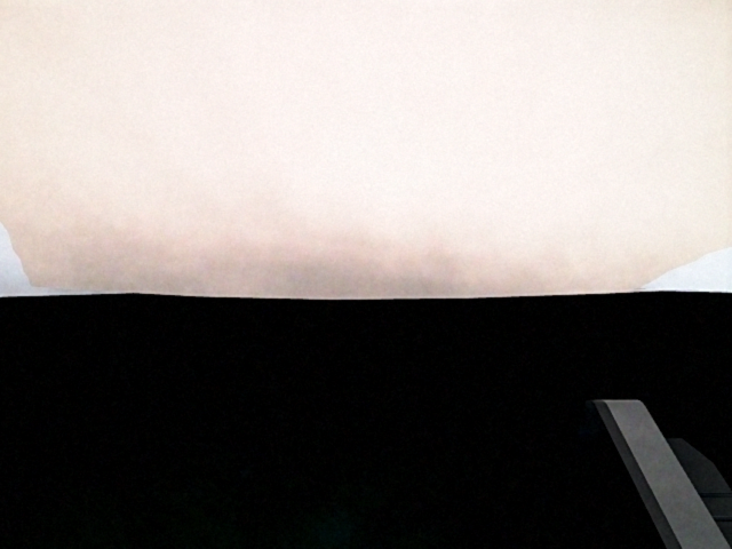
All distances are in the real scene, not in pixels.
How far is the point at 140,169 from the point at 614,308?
7.8cm

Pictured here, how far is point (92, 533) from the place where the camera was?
0.459 feet

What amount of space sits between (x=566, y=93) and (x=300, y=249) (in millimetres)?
42

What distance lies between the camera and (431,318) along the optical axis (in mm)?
119

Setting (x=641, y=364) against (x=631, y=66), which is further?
(x=641, y=364)

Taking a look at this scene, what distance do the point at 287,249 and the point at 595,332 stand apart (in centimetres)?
5.5

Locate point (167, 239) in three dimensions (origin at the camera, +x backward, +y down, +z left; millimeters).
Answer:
(-104, -5, 29)

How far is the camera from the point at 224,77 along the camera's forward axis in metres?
0.093

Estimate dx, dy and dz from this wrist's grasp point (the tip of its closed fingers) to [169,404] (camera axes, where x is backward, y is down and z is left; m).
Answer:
(-0.015, -0.001, 0.023)

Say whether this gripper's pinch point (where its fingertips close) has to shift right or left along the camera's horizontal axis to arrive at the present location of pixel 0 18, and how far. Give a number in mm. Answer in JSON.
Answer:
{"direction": "left", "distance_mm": 34}

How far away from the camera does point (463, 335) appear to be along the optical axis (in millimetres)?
121

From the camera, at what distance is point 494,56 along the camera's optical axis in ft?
0.296

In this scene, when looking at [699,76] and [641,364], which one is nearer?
[699,76]

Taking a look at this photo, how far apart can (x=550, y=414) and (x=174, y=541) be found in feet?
0.252

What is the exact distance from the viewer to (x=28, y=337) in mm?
119

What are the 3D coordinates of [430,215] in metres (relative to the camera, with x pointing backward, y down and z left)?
(-0.101, -0.008, -0.009)

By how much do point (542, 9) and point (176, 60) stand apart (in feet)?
0.151

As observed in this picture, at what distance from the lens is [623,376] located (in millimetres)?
126

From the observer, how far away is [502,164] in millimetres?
97

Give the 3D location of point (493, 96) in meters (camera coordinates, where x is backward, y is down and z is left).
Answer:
(-0.093, -0.023, -0.016)

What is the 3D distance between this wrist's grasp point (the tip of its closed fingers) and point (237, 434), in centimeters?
2.3

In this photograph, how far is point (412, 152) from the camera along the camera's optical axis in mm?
96

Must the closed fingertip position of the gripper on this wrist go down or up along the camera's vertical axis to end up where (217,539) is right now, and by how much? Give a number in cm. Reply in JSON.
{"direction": "down", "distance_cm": 2.9}

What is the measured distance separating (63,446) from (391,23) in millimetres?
94
